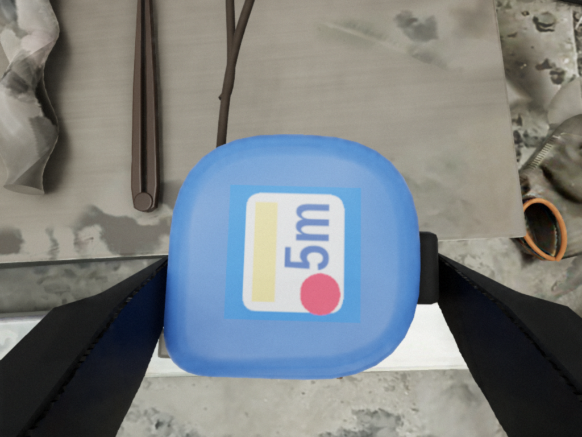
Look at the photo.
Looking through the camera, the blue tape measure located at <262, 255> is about 6.7 cm away.
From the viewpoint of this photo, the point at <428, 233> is 7.4 cm away.
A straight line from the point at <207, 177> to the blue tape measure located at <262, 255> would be 2.2 cm long.
